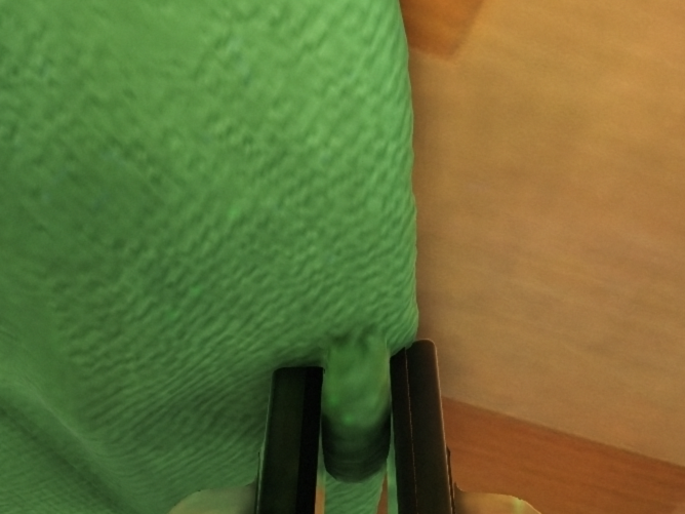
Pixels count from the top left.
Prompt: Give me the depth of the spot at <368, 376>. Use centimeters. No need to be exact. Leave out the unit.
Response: 12

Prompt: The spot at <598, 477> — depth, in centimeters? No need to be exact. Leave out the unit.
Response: 18

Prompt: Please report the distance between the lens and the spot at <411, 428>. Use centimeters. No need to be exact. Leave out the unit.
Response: 12

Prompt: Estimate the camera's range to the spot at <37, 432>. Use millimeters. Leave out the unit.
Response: 160

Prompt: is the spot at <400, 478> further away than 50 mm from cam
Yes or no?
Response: yes

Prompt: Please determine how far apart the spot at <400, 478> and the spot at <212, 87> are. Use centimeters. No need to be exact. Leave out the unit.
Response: 5

